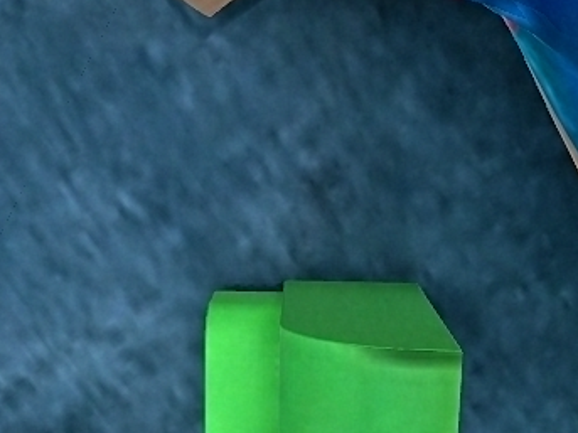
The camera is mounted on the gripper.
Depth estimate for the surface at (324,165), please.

8.7 inches

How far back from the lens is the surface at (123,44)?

8.6 inches

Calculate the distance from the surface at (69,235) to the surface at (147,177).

1.0 inches

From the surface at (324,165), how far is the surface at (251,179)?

0.7 inches

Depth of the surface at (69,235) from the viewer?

8.8 inches

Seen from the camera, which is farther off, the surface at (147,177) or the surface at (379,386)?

the surface at (147,177)

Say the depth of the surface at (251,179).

8.8 inches

